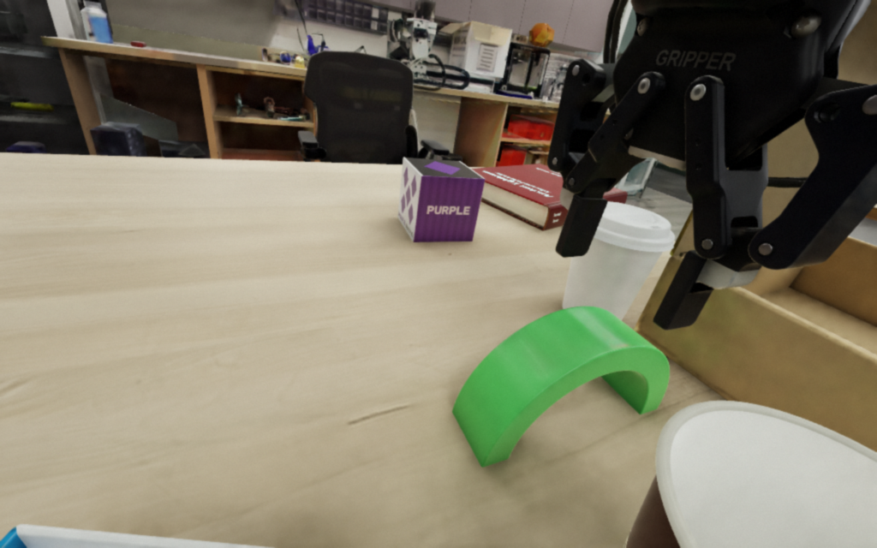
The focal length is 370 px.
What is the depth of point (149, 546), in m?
0.080
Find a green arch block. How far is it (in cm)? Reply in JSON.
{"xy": [582, 356], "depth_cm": 19.7}
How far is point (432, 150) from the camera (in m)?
1.610
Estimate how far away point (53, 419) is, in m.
0.196
